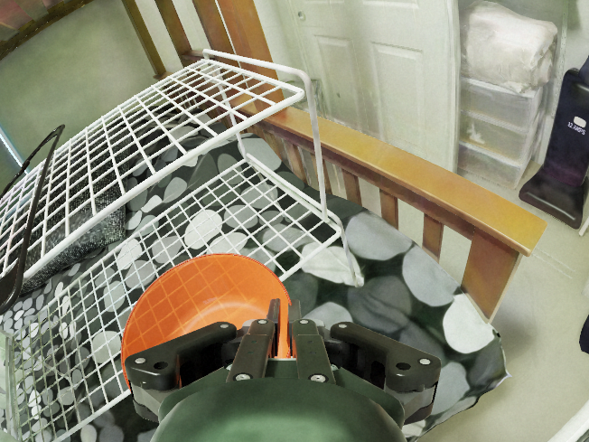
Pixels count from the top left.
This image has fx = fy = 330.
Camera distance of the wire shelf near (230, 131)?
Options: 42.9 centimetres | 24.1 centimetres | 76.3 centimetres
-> 24.1 centimetres
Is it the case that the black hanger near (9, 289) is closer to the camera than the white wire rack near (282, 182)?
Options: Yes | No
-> Yes
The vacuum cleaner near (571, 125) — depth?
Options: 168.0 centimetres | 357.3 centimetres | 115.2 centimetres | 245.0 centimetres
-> 115.2 centimetres
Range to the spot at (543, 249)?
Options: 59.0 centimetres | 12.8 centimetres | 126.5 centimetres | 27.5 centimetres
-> 126.5 centimetres
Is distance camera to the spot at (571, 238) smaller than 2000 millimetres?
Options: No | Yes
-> Yes
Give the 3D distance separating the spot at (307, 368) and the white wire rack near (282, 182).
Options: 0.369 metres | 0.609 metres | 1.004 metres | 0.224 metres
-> 0.369 metres
